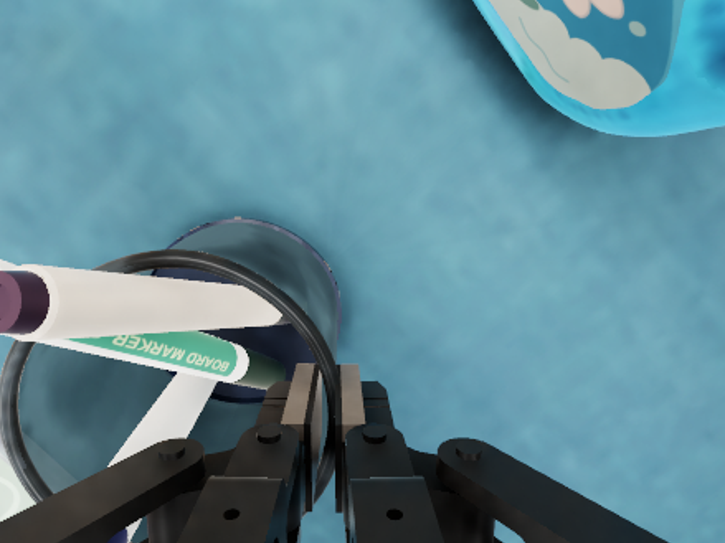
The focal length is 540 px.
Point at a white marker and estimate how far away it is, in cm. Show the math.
Position in the image: (98, 309)
Opposite edges: (127, 273), (127, 335)
Apparent size = 335 - 273 = 62 px
Physical size ≈ 1.3 cm
Distance from the camera = focal length · physical size / apparent size = 540 · 1.3 / 62 = 11.3 cm
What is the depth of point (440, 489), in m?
0.101
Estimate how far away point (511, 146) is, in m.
0.218
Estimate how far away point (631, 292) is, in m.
0.233
